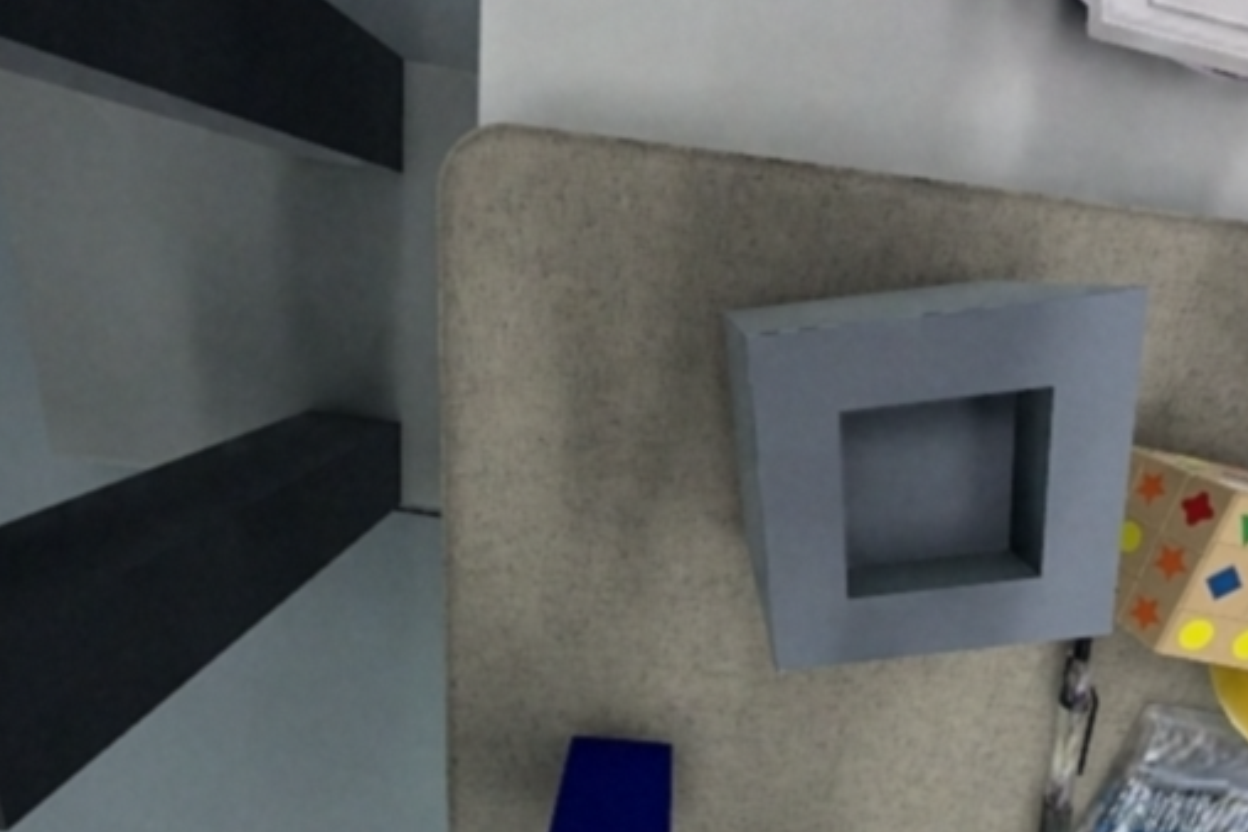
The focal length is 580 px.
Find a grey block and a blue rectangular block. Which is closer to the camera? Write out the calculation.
Grey block: pixel (983, 503), depth ≈ 15.8 cm
Blue rectangular block: pixel (626, 830), depth ≈ 21.3 cm
Comparison: 15.8 < 21.3
Closer to the camera: grey block
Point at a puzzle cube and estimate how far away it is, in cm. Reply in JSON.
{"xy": [1219, 596], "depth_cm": 17.6}
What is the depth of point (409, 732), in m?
1.166
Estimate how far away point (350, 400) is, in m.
0.905
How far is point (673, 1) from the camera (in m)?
0.218
